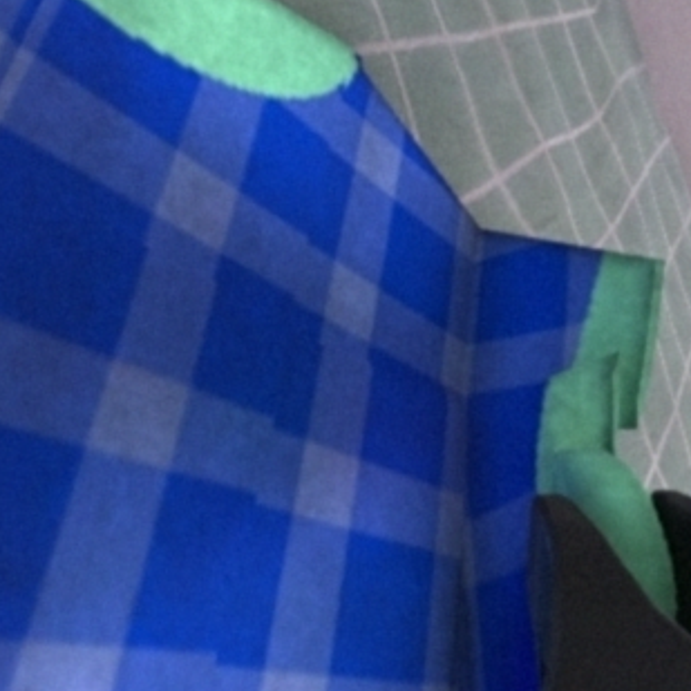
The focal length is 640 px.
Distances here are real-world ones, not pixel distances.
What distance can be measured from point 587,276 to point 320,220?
64 millimetres

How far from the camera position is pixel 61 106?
0.100 metres

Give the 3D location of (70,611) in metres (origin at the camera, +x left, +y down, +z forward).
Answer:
(0.038, 0.036, 0.090)

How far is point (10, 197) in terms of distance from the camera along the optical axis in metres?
0.093

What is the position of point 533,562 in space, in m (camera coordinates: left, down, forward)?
(-0.032, 0.036, 0.108)

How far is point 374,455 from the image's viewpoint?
0.136m

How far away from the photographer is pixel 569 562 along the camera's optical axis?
8.3cm

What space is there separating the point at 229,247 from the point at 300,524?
5.3 cm

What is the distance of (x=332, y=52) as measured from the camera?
150mm

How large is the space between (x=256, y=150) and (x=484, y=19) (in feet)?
0.457

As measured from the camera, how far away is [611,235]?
0.905ft

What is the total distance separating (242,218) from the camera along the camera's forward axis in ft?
0.403

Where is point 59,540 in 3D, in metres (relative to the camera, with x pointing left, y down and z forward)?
(0.039, 0.027, 0.091)

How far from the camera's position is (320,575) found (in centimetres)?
12.1

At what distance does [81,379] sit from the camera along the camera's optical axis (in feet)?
0.316
